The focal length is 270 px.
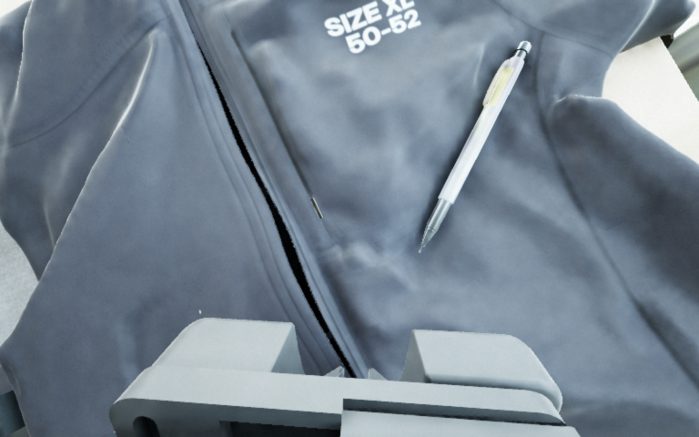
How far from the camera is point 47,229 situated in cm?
18.9

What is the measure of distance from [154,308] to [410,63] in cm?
21.4

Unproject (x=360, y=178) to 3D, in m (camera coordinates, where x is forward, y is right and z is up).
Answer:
(0.153, 0.006, 0.022)

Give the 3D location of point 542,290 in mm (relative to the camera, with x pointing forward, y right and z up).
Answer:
(159, 114, -43)

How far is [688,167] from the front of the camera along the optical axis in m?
0.14

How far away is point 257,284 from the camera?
0.16 metres

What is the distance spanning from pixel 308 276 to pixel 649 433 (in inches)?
8.20

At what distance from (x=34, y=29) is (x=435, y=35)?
253 mm

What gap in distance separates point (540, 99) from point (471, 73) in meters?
0.05

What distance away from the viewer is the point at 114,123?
17.9cm

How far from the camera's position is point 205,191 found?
0.554 ft

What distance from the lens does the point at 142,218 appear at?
16.3 cm

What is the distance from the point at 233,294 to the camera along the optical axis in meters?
0.16

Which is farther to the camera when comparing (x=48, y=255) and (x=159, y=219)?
(x=48, y=255)

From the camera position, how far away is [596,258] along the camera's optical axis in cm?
15.7

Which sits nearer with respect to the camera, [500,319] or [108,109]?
[500,319]

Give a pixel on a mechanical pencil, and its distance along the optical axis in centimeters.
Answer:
[457,177], 16.1 centimeters
